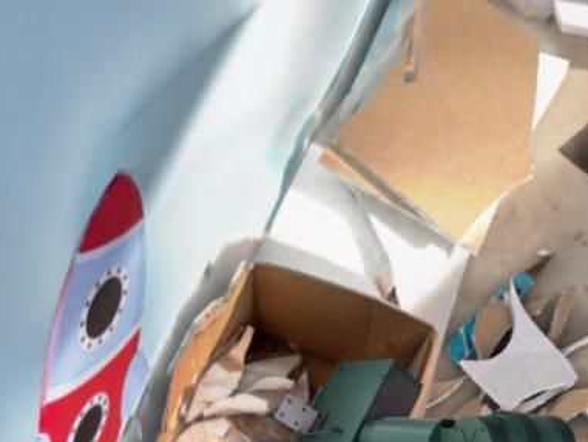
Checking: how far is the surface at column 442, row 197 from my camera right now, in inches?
47.0
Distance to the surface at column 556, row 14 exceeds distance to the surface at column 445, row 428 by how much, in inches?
23.8
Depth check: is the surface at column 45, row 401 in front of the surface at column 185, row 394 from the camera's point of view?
yes
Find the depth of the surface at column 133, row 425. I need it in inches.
38.4
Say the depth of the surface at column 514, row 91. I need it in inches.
50.4
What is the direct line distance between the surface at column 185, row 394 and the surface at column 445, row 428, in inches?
14.1
